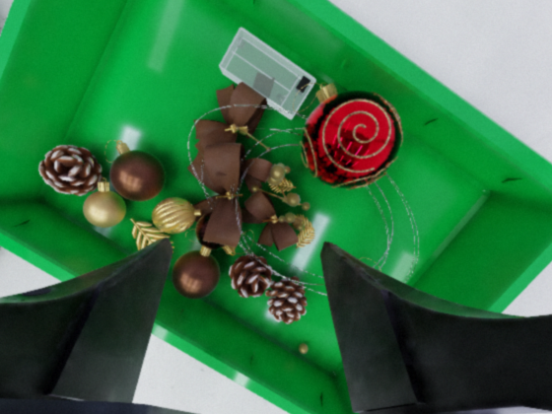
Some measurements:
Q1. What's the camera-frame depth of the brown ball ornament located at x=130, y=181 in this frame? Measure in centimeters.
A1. About 17 centimetres

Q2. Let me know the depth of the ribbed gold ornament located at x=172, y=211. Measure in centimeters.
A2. About 19 centimetres

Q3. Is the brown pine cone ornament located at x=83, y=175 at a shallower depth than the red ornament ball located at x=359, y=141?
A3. No

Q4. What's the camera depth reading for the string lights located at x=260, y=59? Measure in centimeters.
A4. About 19 centimetres

